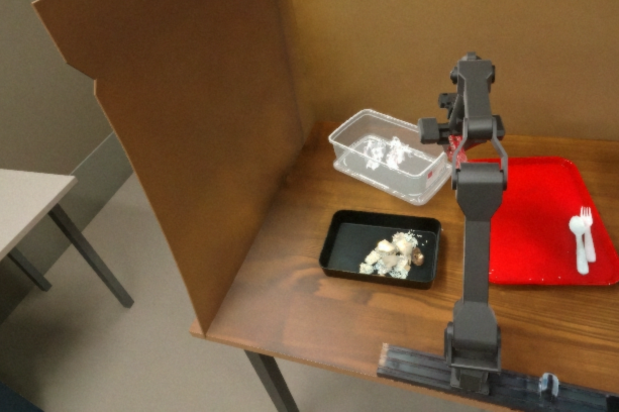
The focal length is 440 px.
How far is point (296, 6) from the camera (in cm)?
127.9
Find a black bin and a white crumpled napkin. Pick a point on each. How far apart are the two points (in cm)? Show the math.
Black bin: pixel (353, 234), depth ≈ 112.5 cm
White crumpled napkin: pixel (397, 157), depth ≈ 128.7 cm
Offset in the image plane ≈ 24.5 cm
Depth offset = 128.7 − 112.5 = 16.2 cm
Total distance = √(offset in the image plane² + depth offset²) = √(24.5² + 16.2²) = 29.4 cm
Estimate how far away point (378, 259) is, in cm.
104.3
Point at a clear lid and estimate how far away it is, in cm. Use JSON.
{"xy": [446, 177], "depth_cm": 123.6}
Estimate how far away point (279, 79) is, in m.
1.23
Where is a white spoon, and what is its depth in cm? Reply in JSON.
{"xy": [577, 221], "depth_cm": 104.5}
